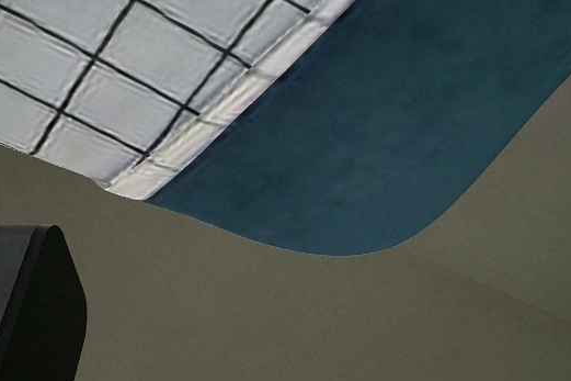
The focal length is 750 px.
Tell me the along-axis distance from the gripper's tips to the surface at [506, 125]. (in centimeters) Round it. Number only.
22
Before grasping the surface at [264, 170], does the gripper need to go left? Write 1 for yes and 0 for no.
1
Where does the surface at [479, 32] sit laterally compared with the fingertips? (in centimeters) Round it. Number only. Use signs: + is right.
7
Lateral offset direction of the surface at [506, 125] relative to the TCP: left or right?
right
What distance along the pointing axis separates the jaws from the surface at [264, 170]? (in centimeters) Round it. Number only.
22
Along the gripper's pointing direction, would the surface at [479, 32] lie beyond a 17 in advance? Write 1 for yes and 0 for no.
0
